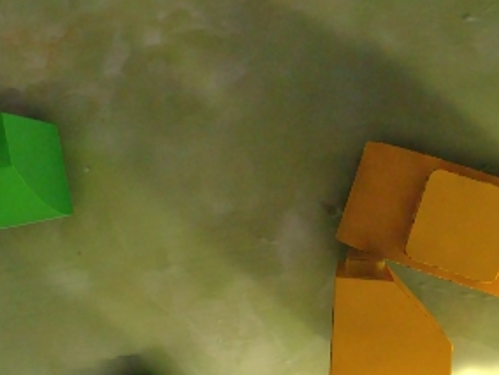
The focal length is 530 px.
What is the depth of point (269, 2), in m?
0.172
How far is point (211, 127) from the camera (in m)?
0.176
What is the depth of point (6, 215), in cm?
17.0
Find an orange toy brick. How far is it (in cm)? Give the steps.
Location: (404, 342)
Edge pixels: (332, 316), (437, 323)
Span in the image = sqrt((437 - 332)^2 + (323 - 316)^2) = 105 px
Real span ≈ 2.8 cm
Depth = focal length * real span / span in the image = 530 * 2.8 / 105 = 14.1 cm
